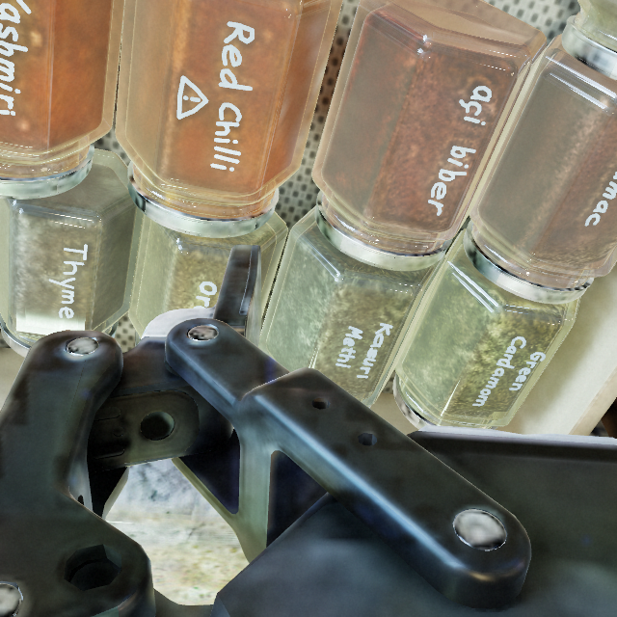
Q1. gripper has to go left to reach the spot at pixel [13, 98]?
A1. yes

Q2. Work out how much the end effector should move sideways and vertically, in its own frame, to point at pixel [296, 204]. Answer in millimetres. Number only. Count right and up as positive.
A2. [-45, -49]

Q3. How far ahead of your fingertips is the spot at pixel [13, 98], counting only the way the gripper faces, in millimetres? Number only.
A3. 80

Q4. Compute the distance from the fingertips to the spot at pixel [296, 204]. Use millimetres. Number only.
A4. 187

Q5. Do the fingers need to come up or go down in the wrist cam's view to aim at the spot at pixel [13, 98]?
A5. up

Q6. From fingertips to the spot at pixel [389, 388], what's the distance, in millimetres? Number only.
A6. 277

